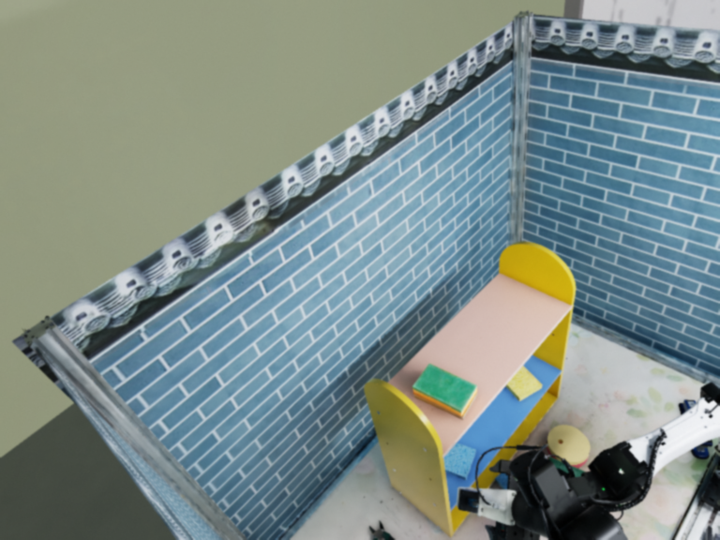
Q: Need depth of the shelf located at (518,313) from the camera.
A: 120 cm
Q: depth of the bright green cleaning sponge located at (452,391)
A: 103 cm
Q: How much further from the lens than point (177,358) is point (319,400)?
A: 36 cm
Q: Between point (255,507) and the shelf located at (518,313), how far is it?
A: 79 cm
